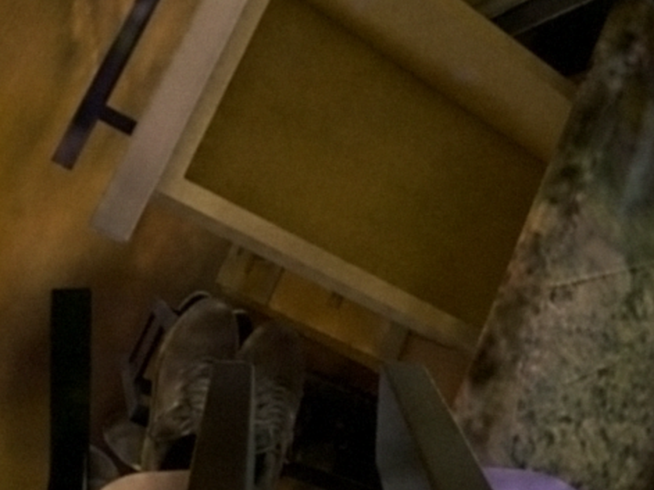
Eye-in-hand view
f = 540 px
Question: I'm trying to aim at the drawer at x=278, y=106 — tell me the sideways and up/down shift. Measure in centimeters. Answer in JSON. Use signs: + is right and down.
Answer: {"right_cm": -0.6, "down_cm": -5.1}

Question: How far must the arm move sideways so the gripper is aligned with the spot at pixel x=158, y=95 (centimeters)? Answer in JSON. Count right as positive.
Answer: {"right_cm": -6.1}

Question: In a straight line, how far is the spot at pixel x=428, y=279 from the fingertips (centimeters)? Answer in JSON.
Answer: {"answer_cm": 32.1}

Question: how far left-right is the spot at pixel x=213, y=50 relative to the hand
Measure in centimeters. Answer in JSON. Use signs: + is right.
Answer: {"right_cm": -3.7}

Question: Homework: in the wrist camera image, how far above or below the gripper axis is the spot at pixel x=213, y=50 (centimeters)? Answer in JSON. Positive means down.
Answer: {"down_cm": -7.7}

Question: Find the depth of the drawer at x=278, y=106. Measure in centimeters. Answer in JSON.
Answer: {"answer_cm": 35.9}

